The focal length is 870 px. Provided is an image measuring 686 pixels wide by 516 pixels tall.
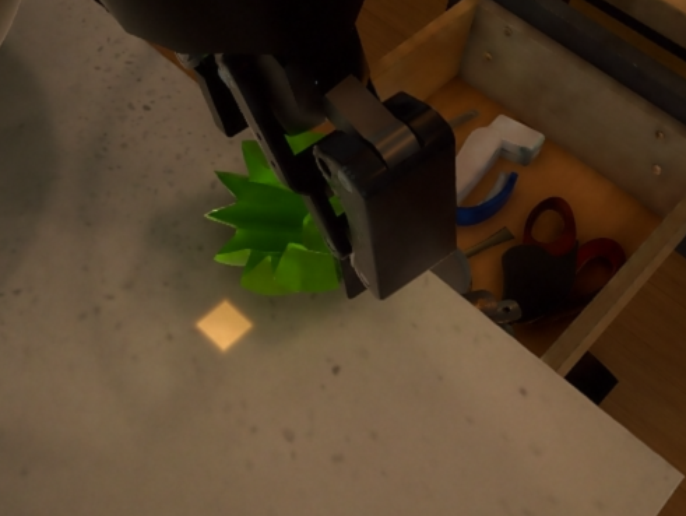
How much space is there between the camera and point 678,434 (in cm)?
132.1

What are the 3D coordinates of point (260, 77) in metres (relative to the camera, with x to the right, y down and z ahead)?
(-0.021, -0.046, 0.222)

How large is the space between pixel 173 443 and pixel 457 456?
0.10 metres

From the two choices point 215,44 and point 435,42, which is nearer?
point 215,44

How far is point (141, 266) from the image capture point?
329 millimetres

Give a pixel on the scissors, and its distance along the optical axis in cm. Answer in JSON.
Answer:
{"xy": [535, 281], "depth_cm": 68.8}

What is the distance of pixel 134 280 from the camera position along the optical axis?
32.6 centimetres

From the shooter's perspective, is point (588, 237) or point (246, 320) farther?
point (588, 237)

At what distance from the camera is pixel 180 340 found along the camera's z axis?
1.031ft

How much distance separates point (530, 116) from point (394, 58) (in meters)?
0.16

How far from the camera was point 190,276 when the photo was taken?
0.33m

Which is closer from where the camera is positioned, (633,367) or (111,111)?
(111,111)

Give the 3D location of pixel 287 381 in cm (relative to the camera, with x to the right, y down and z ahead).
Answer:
(-2.0, 4.3, 31.0)

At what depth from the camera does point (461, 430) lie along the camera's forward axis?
30.6cm

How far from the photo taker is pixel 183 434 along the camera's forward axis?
296 millimetres

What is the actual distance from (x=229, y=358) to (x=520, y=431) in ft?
0.35

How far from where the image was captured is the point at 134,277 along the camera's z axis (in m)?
0.33

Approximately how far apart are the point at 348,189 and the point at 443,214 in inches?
1.31
